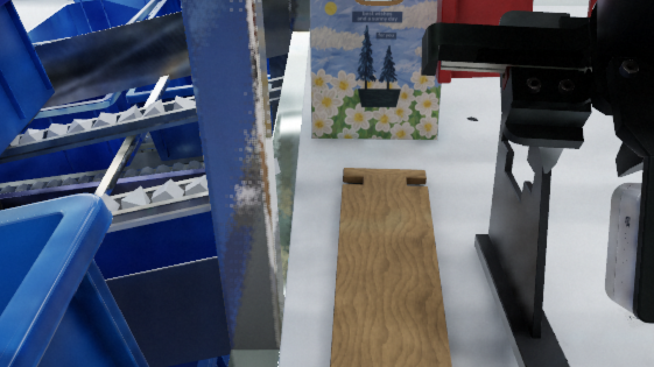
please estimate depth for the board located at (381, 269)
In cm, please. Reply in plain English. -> 43.7 centimetres, roughly.
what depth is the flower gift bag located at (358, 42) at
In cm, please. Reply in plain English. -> It's about 56.4 centimetres away.
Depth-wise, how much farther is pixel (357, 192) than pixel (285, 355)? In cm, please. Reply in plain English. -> Around 12.7 centimetres deeper.
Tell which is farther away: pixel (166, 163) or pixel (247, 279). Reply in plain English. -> Pixel (166, 163) is farther.
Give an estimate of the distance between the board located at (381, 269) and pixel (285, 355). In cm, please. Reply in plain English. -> Roughly 9.1 centimetres in a straight line.
